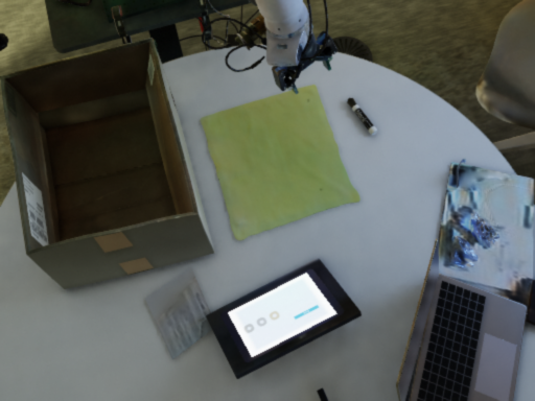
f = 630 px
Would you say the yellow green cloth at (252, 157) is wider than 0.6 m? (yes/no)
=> No
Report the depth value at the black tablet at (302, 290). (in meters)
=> Approximately 1.42 m
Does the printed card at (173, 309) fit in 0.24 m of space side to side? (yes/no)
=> Yes
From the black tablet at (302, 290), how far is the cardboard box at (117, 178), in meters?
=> Approximately 0.55 m
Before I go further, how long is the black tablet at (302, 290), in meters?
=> Approximately 0.29 m
